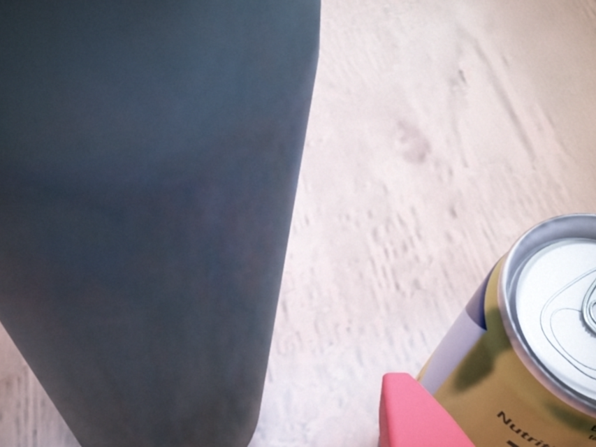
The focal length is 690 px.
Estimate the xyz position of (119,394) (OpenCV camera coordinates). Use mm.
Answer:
(-41, 39, 157)

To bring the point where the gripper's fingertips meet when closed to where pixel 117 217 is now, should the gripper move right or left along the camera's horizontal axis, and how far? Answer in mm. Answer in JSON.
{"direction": "left", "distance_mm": 27}

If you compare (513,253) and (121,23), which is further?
(513,253)

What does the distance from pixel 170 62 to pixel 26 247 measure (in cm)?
3.9

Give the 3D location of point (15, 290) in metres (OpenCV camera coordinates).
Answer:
(-0.049, 0.012, 0.118)

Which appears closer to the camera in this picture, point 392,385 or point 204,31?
point 204,31

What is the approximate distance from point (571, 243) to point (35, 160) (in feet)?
0.41

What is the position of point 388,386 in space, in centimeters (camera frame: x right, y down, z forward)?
(1.6, 2.9, 12.2)

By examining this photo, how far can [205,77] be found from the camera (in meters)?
0.09

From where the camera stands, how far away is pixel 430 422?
114 millimetres

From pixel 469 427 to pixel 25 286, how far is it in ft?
0.38

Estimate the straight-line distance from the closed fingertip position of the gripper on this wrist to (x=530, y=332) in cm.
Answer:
5.4

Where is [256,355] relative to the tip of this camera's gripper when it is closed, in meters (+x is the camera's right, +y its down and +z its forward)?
(-0.013, 0.003, 0.055)

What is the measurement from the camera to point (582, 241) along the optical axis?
16.4 cm

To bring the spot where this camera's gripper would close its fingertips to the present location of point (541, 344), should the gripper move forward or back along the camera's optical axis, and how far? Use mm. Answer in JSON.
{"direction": "forward", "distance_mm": 21}

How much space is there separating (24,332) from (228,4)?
8.6 cm

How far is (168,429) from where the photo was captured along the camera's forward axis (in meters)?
0.18

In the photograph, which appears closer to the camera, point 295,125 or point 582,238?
point 295,125

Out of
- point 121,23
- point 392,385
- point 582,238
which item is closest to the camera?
point 121,23

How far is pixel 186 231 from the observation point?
0.10 metres

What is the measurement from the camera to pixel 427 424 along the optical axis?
0.373 feet

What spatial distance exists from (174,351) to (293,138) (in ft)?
0.18

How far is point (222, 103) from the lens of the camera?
89mm

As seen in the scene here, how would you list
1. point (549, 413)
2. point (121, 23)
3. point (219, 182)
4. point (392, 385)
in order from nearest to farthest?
point (121, 23)
point (219, 182)
point (392, 385)
point (549, 413)

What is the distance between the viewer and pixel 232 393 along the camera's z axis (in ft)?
0.61

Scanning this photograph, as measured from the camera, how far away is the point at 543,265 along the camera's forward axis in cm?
15.9
